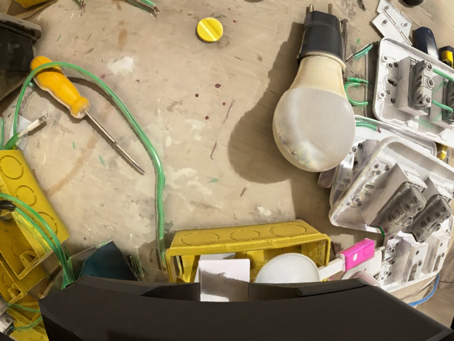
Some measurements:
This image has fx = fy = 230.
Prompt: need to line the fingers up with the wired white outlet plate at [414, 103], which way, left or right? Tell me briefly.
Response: Right, that's it.

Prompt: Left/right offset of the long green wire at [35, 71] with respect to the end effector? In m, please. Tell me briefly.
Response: Probably 0.152 m left.

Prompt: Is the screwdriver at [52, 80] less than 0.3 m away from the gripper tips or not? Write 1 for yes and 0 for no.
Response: 1

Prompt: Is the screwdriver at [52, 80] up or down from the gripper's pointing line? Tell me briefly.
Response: The gripper should go up.

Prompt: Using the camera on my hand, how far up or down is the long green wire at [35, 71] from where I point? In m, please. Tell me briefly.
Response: Shift 0.145 m up to line up.

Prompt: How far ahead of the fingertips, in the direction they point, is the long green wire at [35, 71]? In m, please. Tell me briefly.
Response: The long green wire at [35, 71]: 0.008 m.

